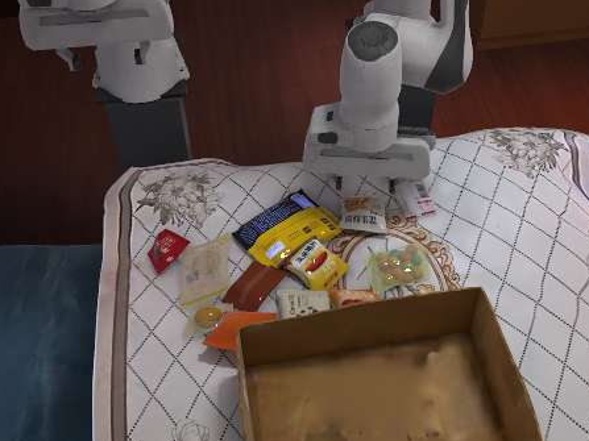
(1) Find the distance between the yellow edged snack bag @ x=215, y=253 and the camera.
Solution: Around 1.22 m.
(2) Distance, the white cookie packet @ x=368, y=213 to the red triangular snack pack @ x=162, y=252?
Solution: approx 0.34 m
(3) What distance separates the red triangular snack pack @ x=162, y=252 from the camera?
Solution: Approximately 1.25 m.
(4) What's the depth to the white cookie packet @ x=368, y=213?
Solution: The camera is 1.28 m from the white cookie packet @ x=368, y=213.
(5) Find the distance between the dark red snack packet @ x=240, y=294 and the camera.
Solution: It's about 1.19 m away.
